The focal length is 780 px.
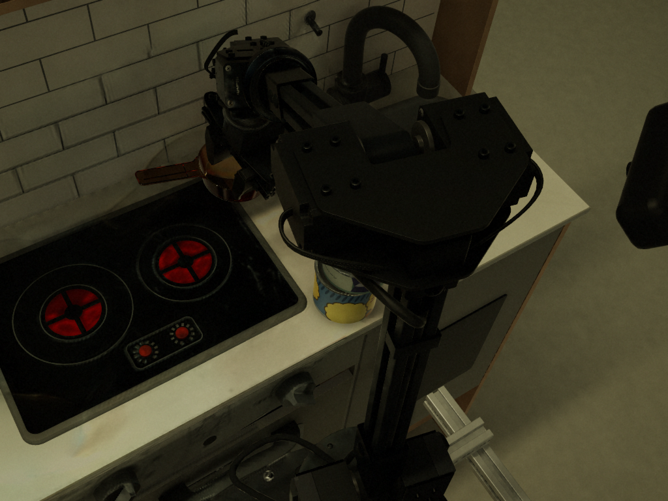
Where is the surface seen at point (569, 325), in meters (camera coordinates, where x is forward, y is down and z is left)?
(1.562, 0.152, -0.475)

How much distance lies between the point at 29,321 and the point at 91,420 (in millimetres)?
116

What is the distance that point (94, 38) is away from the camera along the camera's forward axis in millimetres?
667

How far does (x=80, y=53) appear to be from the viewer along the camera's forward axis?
671 millimetres

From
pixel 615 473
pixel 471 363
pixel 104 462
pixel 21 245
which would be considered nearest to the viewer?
pixel 104 462

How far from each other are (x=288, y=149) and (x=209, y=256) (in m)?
0.467

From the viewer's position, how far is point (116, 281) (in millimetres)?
743

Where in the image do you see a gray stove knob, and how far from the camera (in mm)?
(291, 389), 742 mm

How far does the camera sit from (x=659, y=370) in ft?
4.984

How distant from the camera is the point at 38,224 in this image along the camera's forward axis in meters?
0.778

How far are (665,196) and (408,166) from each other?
132mm

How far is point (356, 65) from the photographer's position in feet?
2.706

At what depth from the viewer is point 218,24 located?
0.734 metres

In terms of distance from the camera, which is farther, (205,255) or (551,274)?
(551,274)

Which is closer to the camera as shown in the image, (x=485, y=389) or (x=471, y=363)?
(x=471, y=363)

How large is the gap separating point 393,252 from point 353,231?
1.9cm

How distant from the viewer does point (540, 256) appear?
0.901 meters

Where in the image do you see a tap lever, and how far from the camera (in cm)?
(382,63), 86.5 cm

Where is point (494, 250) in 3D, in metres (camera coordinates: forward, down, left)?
(0.805, 0.000, -0.167)
